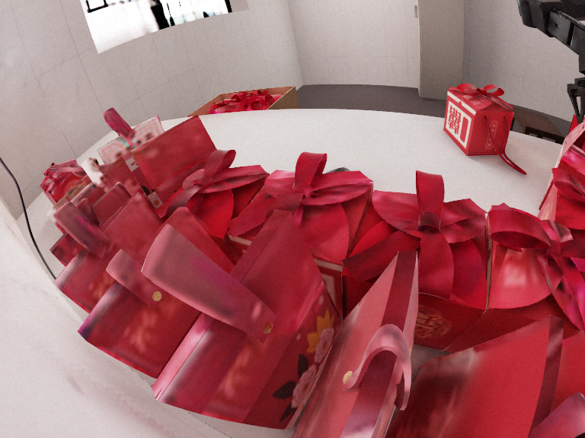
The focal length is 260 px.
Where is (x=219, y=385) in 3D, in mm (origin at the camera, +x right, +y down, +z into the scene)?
(-31, 70, 90)

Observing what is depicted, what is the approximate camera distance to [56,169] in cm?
27.5

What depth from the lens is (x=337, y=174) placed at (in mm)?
213

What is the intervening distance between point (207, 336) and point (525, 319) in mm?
177

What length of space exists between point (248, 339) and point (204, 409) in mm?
38

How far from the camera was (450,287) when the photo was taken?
0.374 ft

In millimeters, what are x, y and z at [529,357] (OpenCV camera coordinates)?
(95, 55, 61)

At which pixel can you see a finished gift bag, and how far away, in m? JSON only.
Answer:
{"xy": [366, 344], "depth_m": 0.086}

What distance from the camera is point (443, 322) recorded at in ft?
0.485

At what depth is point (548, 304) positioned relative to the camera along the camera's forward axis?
10.2cm

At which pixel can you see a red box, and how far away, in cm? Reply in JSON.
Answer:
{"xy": [482, 129], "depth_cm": 32.5}

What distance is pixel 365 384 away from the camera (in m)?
0.067

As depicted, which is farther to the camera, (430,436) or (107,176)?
(107,176)

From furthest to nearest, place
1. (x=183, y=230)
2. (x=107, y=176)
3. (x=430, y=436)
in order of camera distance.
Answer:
(x=107, y=176) > (x=183, y=230) > (x=430, y=436)

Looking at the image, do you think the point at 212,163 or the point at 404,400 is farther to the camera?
the point at 212,163

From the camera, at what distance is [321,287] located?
0.160 meters

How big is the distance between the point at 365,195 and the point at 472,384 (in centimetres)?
15.9

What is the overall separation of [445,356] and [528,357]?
8.2cm

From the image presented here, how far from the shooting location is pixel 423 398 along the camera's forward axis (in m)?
0.124
